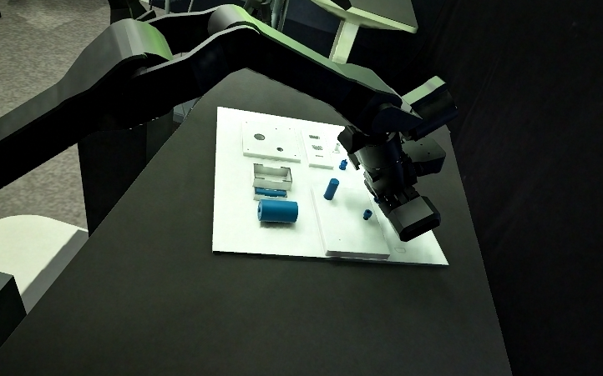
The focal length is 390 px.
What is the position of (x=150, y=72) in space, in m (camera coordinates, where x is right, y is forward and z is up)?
(-0.112, 0.292, 0.086)

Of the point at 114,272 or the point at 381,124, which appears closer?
the point at 381,124

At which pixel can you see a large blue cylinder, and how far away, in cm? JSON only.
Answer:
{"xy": [270, 208], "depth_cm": 59.4}

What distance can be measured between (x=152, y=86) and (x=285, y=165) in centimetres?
44.4

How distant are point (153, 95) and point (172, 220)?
304 millimetres

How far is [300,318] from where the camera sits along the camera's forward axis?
51.0cm

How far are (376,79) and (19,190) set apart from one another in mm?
1691

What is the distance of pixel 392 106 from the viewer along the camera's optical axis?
1.416ft

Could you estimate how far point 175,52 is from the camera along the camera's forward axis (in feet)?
1.21

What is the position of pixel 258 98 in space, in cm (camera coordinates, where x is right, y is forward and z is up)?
(-9.9, 90.7, 20.6)

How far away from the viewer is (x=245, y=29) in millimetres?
317

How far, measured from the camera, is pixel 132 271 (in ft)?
1.63

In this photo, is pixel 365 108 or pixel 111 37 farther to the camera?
pixel 365 108

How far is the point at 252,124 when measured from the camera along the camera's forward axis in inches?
31.19

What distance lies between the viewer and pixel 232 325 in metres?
0.48

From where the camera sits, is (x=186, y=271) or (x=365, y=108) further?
(x=186, y=271)

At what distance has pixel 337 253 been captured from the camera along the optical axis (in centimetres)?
59.2

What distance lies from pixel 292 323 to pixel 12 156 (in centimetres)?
35.1
